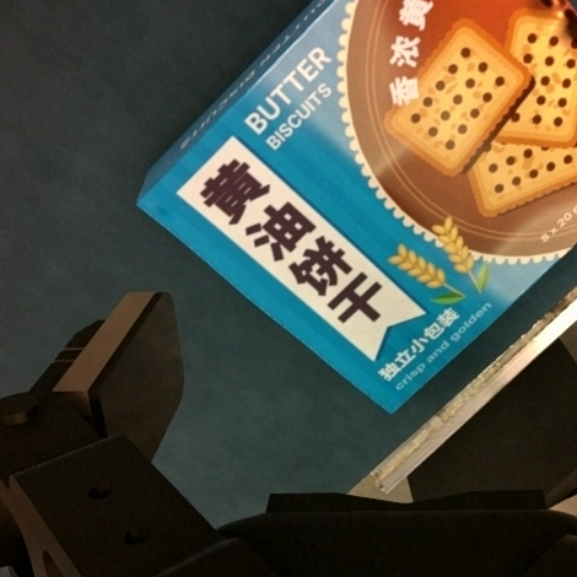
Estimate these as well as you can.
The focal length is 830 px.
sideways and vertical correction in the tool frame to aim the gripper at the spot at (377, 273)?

Left: 0.5 inches / down: 2.3 inches

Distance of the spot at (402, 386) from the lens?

14.0 inches

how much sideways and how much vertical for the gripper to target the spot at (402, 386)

Left: 0.1 inches / down: 4.4 inches

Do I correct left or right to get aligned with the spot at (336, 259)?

Left

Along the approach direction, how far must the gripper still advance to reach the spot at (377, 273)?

6.4 inches

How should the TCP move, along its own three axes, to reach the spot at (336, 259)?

Left: 1.1 inches / down: 2.0 inches / forward: 6.3 inches

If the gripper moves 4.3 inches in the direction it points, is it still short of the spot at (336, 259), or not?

Yes

